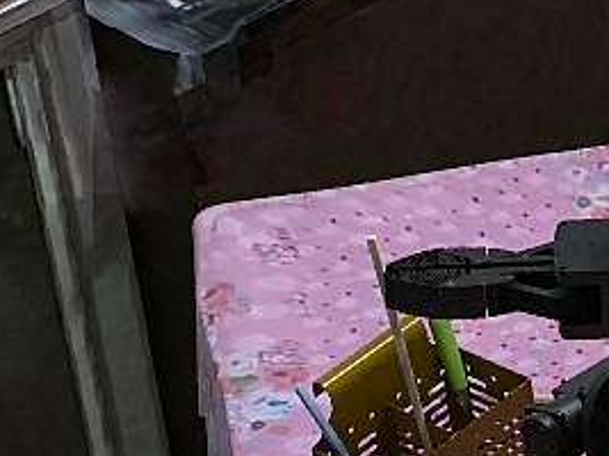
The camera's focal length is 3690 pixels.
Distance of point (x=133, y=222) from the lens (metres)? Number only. 3.71
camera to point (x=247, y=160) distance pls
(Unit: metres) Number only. 3.59
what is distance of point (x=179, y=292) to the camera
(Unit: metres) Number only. 3.69
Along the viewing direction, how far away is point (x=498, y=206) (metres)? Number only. 3.07
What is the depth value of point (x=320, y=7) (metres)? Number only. 3.57
